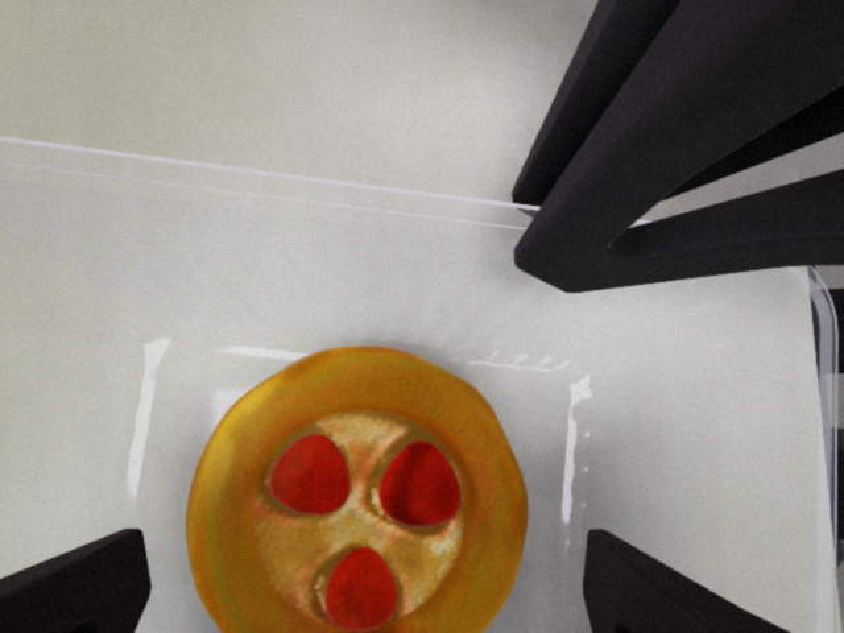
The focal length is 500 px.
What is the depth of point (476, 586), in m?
0.104
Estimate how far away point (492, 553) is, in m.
0.105
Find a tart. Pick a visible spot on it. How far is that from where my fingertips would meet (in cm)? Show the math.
Where the fingertips would meet: at (366, 558), depth ≈ 9.1 cm
Tart: at (346, 491), depth ≈ 10.3 cm
Ahead = object depth − fingertip depth = 10.3 − 9.1 = 1.2 cm
Right of the fingertips ≈ -0.6 cm
Down from the fingertips ≈ -0.8 cm
Straight-line distance = √(ahead² + right² + down²) = √(1.2² + (-0.6)² + (-0.8)²) = 1.6 cm
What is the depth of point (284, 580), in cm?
10.4
